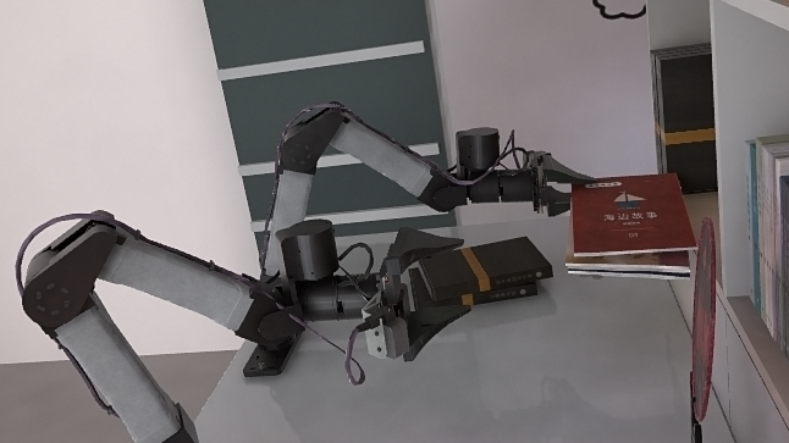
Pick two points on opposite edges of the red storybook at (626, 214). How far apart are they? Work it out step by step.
Physical span ~ 16.2 cm
Endpoints: (572, 218), (686, 211)
Span in pixels = sqrt((686 - 572)**2 + (218 - 211)**2) = 114 px
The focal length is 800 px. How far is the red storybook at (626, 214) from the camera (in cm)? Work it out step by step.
Depth = focal length * physical span / span in pixels = 800 * 16.2 / 114 = 113.7 cm
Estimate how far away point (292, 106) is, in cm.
270.3
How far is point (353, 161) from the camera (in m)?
2.702
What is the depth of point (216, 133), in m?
2.815
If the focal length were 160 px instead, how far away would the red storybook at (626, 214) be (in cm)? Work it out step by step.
Depth = focal length * physical span / span in pixels = 160 * 16.2 / 114 = 22.7 cm
